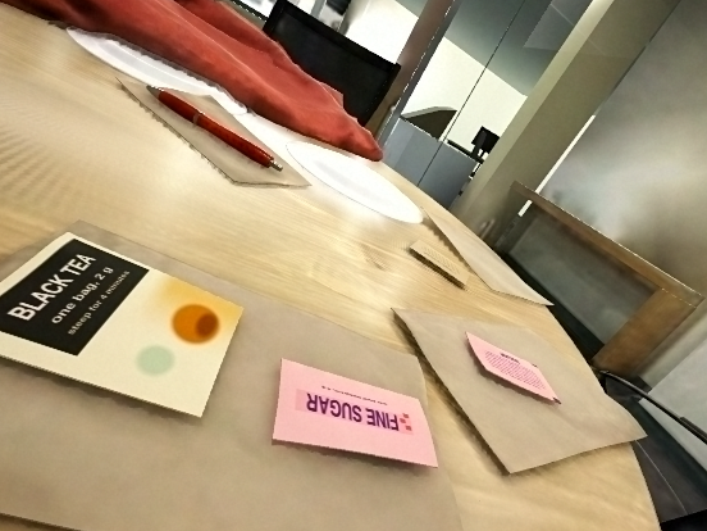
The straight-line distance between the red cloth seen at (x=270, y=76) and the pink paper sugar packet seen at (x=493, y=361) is 51 cm.
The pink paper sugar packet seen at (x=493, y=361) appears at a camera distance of 23 cm.
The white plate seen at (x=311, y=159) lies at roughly 44 cm from the camera.
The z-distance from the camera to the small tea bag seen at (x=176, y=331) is 13 cm.
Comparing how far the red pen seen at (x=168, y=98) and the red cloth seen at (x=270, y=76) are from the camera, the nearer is the red pen.
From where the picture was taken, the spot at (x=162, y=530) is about 9 cm away.
